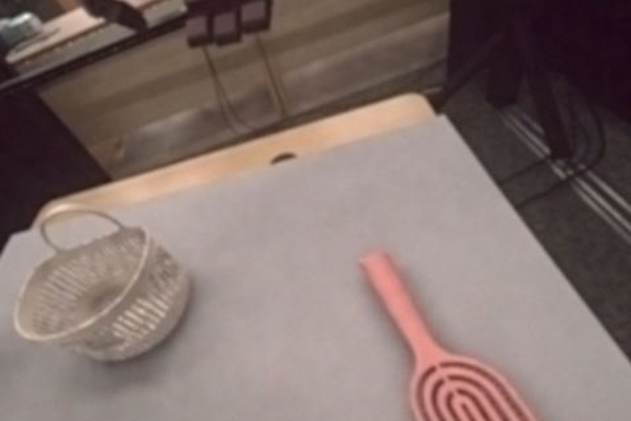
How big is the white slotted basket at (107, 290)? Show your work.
True size ≈ 18.2 cm
Edge pixels: (37, 266), (183, 310)
Size in the image = √((183 − 37)² + (310 − 266)²) = 152 px
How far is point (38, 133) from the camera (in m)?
1.398
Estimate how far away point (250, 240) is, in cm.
43.0
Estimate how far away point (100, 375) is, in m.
0.372
